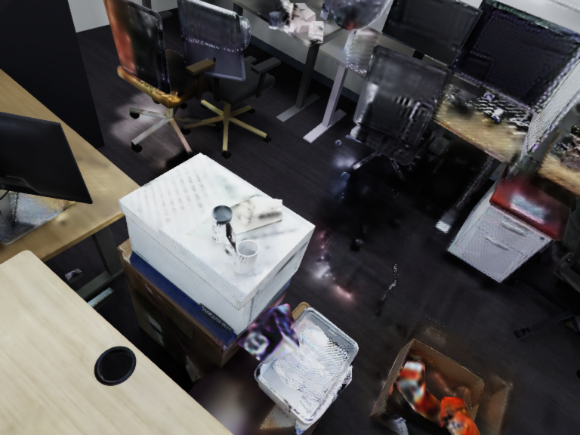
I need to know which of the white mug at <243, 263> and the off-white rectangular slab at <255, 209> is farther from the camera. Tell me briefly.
The off-white rectangular slab, by depth.

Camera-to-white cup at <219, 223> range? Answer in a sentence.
The depth is 948 mm.

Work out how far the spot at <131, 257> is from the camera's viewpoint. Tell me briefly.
Approximately 1218 mm.

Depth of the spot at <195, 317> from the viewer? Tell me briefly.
1132 mm from the camera.

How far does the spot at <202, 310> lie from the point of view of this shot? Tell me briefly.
Roughly 1127 mm from the viewpoint.

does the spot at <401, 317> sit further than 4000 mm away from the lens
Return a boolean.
False

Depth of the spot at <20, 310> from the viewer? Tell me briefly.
About 927 mm from the camera.

